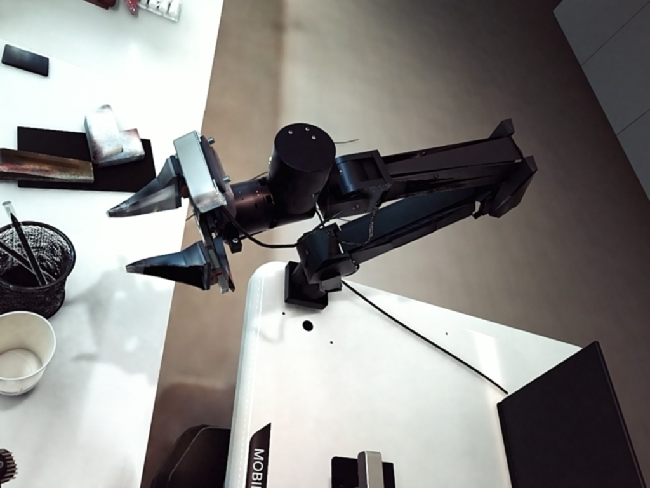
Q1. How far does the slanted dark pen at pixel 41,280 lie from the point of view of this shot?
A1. around 605 millimeters

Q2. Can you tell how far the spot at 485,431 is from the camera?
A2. around 851 millimeters

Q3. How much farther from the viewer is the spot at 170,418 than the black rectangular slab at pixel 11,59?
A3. around 552 millimeters

